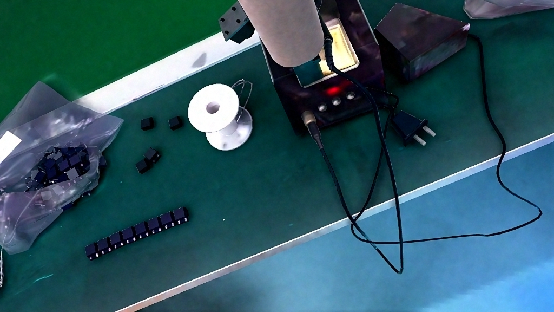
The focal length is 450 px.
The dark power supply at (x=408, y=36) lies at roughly 55.6 centimeters from the camera.
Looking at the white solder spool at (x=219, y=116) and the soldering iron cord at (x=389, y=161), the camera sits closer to the soldering iron cord.
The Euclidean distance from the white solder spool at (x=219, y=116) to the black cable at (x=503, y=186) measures 35.8 centimeters.
